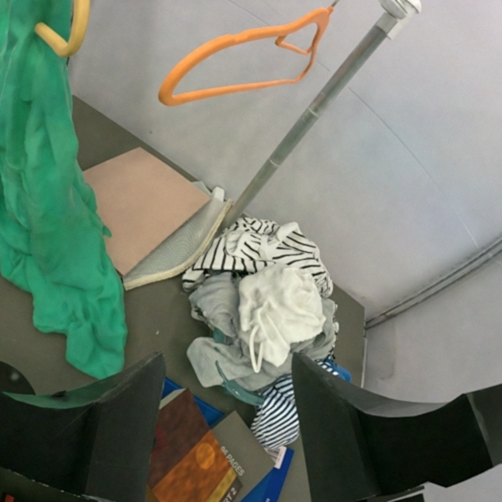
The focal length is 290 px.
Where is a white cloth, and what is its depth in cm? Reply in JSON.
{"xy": [287, 291], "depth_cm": 40.5}
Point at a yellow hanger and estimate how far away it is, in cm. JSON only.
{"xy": [60, 50], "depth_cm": 12.7}
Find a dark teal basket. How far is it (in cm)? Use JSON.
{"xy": [230, 389], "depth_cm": 38.0}
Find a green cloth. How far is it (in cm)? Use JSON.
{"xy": [44, 146], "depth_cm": 23.6}
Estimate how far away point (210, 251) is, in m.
0.514
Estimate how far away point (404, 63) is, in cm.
40.8
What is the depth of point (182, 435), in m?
0.297
